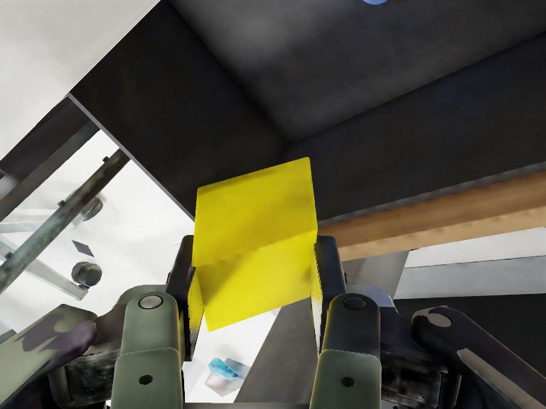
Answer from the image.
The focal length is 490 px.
Q: How far back from the lens is the yellow block at pixel <265, 233>?
A: Around 14.4 centimeters
Q: Find the depth of pixel <310, 13>.
A: Around 28.5 centimeters
Q: If I'm looking through this camera, how far away is pixel <146, 34>?
A: Around 30.3 centimeters
Q: which is deeper pixel <477, 104> or pixel <199, 154>
A: Pixel <199, 154>
